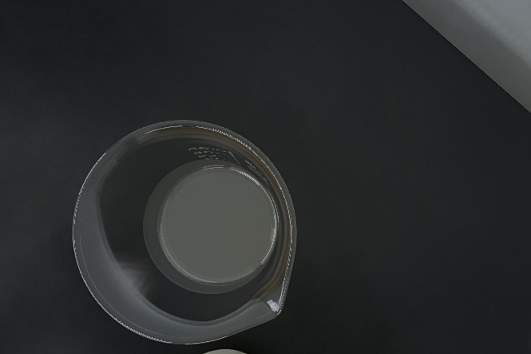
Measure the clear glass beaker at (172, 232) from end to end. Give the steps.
True size ~ 5.2 cm
Edges: (71, 232), (296, 232)
Size in the image = 296 - 71 = 225 px
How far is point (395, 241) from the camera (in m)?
0.15
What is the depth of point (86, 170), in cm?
15.4
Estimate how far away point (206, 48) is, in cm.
15.2
